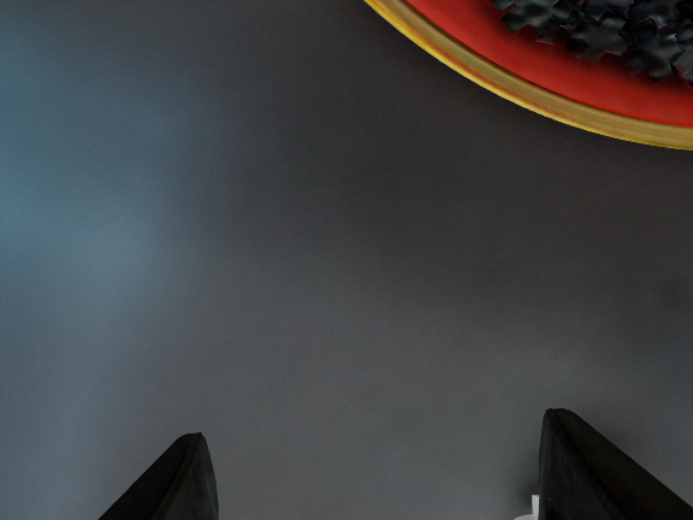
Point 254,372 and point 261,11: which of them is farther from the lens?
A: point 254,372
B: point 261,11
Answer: A: point 254,372
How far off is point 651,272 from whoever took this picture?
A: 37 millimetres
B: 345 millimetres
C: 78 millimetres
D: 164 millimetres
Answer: D: 164 millimetres
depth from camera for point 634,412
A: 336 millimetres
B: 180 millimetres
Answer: B: 180 millimetres
